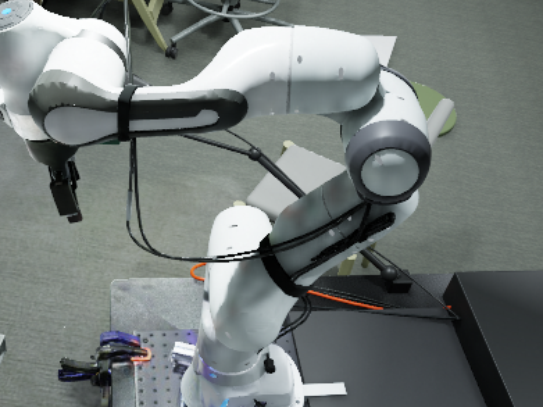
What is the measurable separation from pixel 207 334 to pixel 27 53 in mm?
541

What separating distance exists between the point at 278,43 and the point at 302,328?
80.3 cm

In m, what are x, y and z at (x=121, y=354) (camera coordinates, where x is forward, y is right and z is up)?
(1.417, -0.292, -0.295)

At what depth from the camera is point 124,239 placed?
2.729m

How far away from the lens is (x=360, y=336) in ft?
5.104

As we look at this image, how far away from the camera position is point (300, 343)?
151.6 centimetres

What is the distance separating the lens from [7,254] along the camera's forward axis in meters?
2.578

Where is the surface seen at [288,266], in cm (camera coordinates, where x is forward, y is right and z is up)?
(104.9, 2.3, -8.9)

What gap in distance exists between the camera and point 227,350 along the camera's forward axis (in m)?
1.195

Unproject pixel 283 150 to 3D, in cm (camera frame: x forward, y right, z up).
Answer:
(263.1, 4.4, 18.9)

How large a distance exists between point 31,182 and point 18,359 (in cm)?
82.1

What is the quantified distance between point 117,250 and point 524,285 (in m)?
1.524

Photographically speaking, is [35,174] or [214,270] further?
[35,174]

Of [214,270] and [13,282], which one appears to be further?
[13,282]

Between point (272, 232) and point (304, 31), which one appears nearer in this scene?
point (304, 31)

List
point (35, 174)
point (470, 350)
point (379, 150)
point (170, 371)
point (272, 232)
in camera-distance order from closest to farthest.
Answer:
point (379, 150), point (272, 232), point (170, 371), point (470, 350), point (35, 174)

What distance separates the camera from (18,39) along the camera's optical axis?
87.7 centimetres

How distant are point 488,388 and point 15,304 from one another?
1.592 metres

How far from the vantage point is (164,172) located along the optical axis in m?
3.032

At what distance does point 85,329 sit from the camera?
2414mm

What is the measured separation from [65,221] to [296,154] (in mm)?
915

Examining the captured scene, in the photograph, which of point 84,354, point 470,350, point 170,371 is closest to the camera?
point 170,371

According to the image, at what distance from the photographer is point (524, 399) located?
1.437 m
